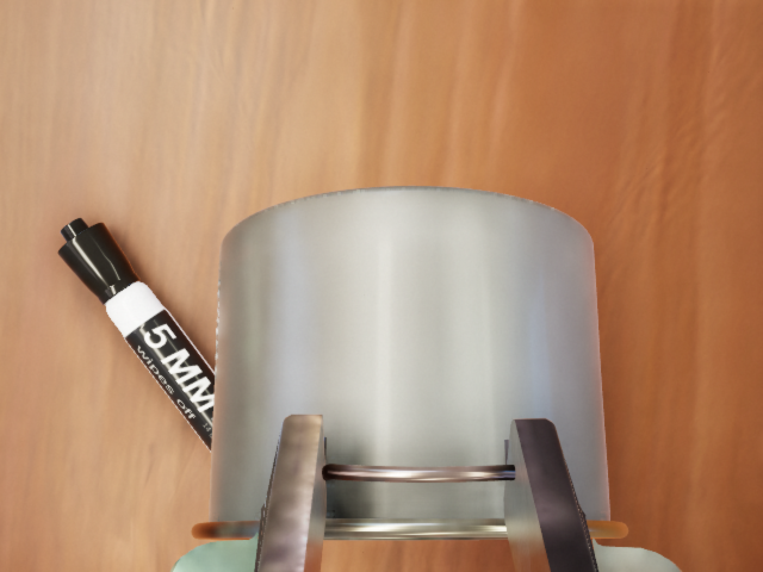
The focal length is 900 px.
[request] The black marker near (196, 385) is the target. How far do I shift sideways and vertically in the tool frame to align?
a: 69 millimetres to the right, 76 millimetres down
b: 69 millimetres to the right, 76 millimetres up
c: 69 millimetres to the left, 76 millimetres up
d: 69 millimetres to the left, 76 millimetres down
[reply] d: 69 millimetres to the left, 76 millimetres down
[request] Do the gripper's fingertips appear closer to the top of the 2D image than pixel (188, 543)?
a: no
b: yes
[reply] b: yes
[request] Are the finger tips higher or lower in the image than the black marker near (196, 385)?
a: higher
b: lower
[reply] b: lower
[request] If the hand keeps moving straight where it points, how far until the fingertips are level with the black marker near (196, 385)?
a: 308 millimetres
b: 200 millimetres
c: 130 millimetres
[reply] c: 130 millimetres
